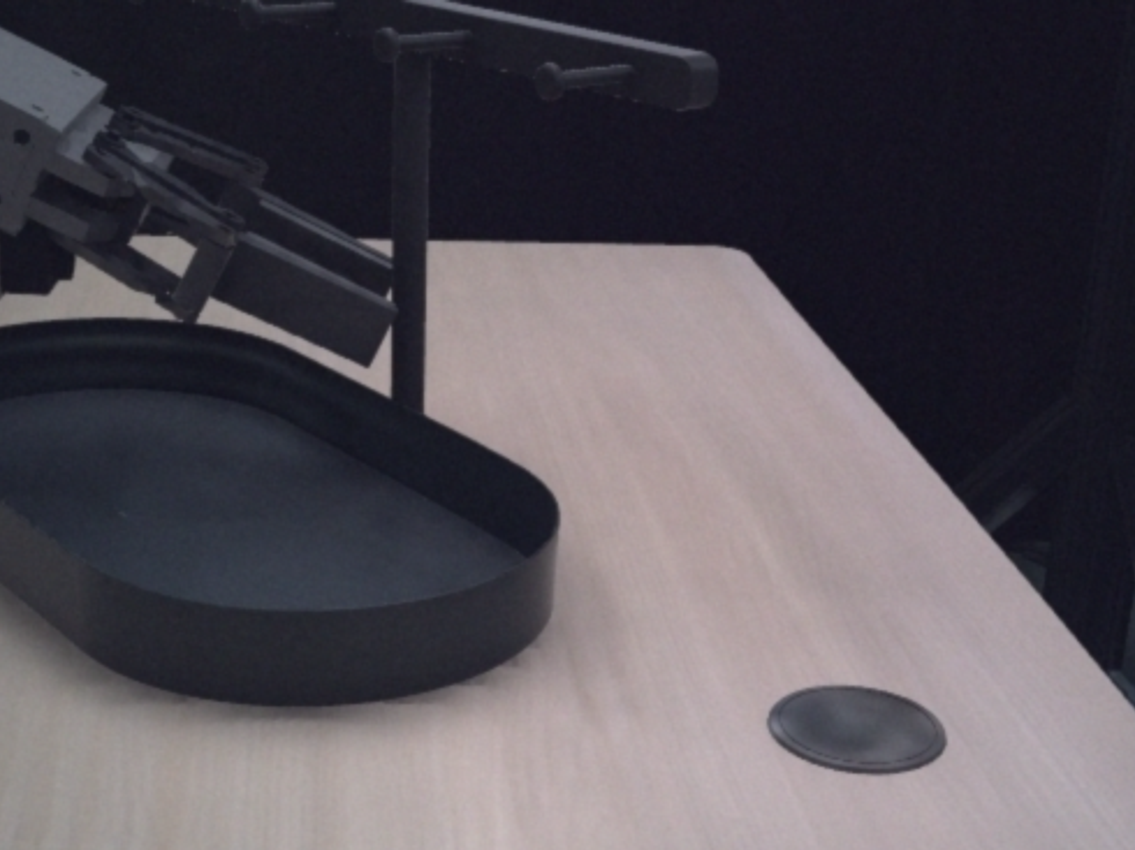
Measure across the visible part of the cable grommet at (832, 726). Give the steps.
True span ≈ 5.1 cm
Endpoints: (767, 721), (946, 737)
Span in pixels = √((946 − 767)² + (737 − 721)²) = 180 px
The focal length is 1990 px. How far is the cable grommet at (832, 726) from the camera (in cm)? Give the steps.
Distance from the camera = focal length × true span ÷ span in pixels = 1990 × 5.1 ÷ 180 = 56.4 cm
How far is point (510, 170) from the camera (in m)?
1.972
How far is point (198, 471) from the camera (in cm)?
72.5
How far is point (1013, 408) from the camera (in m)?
2.266
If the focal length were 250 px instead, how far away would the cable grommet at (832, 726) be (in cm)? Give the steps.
Distance from the camera = focal length × true span ÷ span in pixels = 250 × 5.1 ÷ 180 = 7.1 cm
